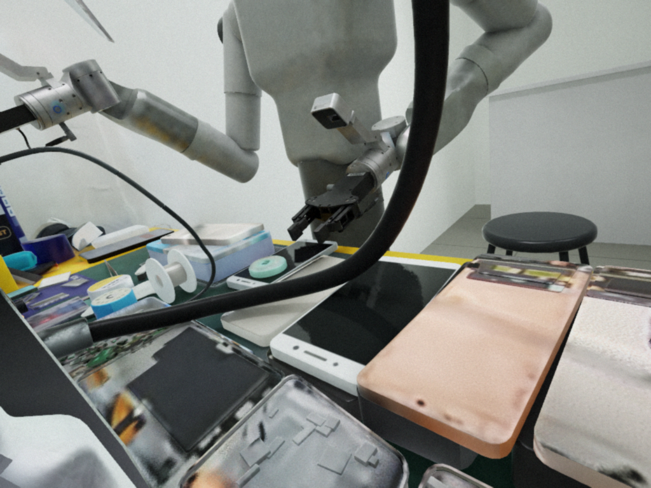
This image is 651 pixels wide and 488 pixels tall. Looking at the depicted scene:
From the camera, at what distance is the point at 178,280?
1.212ft

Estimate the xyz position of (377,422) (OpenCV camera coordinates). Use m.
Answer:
(0.026, 0.088, 0.165)

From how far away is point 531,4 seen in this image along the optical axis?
1.810ft

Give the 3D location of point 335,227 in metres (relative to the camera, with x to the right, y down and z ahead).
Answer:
(0.013, -0.021, 0.427)

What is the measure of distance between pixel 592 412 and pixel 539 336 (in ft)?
0.155

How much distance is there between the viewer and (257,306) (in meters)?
0.303

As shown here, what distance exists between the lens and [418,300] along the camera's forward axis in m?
0.237

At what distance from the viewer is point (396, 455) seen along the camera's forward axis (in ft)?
0.449

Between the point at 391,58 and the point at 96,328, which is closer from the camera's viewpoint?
the point at 96,328

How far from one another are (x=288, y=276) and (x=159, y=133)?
0.519 m

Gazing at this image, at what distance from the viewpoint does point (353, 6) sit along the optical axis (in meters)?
0.515

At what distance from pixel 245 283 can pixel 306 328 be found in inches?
6.01

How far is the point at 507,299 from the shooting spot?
8.01 inches

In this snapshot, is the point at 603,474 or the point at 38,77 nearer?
the point at 603,474

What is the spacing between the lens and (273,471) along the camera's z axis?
14.1 cm

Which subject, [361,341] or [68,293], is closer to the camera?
[361,341]

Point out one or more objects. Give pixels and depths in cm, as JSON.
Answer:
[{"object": "black stool", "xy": [530, 225], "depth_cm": 113.5}]

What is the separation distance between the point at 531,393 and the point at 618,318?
0.075 meters
